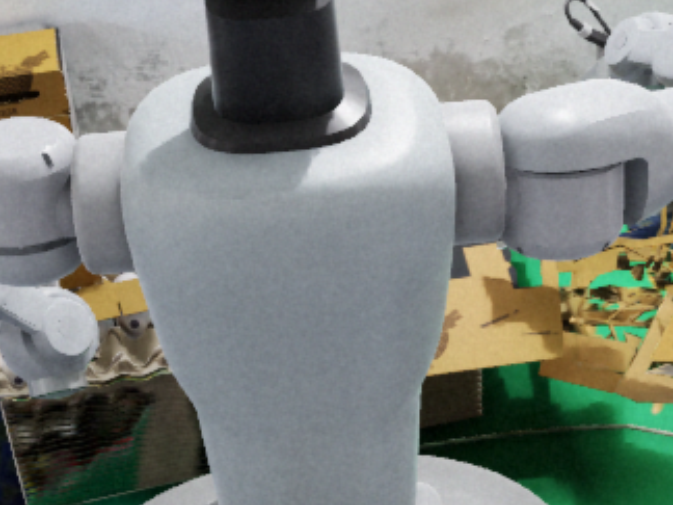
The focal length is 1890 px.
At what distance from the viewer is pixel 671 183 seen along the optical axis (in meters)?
1.507

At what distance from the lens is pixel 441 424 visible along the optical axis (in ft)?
7.682

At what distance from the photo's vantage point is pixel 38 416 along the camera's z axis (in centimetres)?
216.7

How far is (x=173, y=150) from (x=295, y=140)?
0.094 metres

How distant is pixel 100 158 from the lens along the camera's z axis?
146.9 cm

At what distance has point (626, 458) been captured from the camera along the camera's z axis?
227.9cm

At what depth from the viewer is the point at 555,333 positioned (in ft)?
7.282

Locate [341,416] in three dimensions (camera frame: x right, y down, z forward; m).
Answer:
(0.004, 0.132, 1.520)

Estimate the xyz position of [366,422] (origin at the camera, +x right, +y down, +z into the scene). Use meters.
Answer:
(0.025, 0.138, 1.530)

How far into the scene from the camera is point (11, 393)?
7.005 ft

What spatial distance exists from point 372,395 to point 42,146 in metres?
0.327

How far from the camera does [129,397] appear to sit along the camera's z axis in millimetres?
2186

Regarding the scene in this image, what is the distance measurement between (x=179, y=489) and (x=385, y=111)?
0.643 meters

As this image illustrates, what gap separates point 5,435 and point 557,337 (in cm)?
71.0
